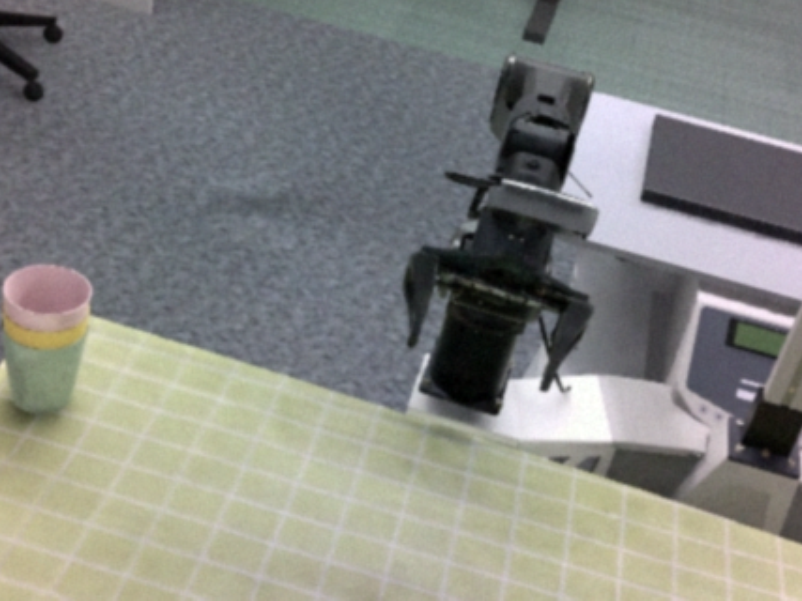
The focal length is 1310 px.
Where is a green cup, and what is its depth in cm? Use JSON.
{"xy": [40, 369], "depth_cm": 114.4}
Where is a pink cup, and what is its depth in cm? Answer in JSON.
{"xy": [57, 301], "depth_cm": 118.7}
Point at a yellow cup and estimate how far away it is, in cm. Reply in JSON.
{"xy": [53, 340], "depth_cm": 112.8}
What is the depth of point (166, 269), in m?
2.743
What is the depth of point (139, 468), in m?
1.146
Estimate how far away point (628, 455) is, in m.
1.407
